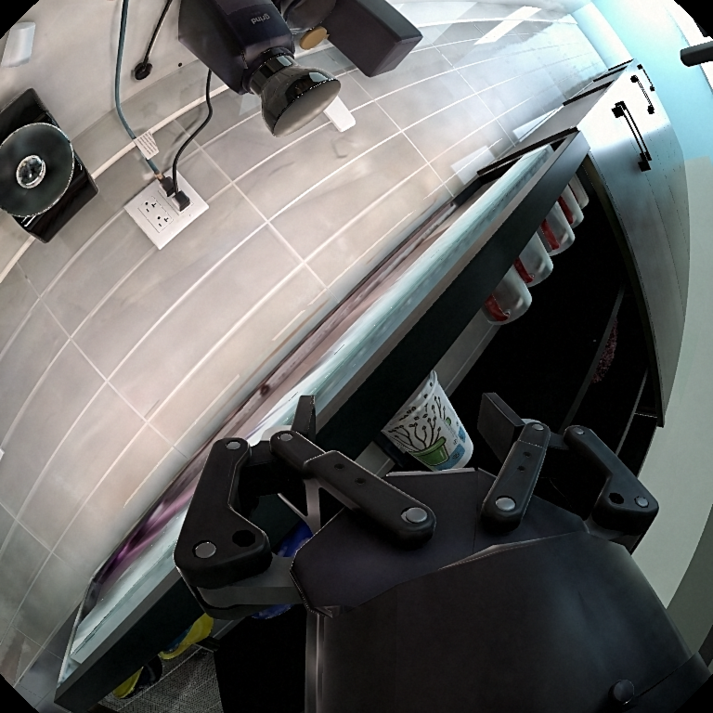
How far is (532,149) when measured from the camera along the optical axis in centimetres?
57.6

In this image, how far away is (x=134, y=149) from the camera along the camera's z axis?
42.6 cm

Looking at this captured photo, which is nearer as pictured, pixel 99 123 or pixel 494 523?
pixel 494 523

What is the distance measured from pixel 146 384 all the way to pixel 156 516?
23.9 cm

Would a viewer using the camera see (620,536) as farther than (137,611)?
No

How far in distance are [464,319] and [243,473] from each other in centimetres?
26.6

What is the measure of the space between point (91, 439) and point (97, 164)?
0.490m

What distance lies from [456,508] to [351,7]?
0.835 meters

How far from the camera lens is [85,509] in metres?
0.424

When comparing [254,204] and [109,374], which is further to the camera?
[254,204]

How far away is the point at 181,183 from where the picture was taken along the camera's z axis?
1.543 feet

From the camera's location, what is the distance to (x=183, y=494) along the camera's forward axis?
47.0 cm

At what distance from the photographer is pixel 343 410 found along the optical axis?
266 mm

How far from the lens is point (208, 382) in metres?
0.524

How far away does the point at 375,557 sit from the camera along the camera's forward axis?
6.7cm

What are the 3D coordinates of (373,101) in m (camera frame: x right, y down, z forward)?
(0.041, -0.602, 0.614)

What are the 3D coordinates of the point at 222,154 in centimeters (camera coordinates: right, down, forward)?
(-25.0, -37.7, 49.9)
